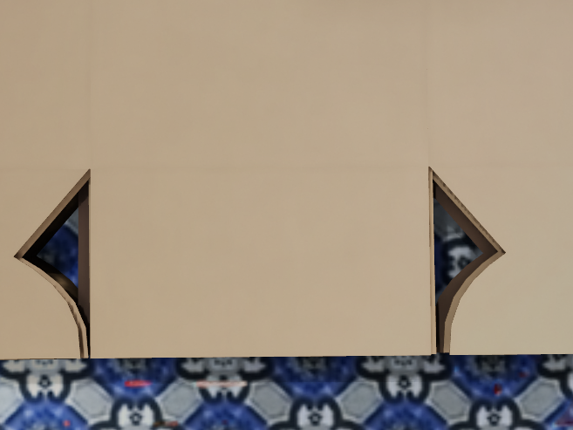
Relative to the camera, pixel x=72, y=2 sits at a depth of 30 centimeters.
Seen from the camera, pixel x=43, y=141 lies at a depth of 30 centimeters.
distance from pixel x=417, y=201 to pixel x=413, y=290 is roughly 3 centimeters
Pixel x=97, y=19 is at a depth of 30 centimeters.
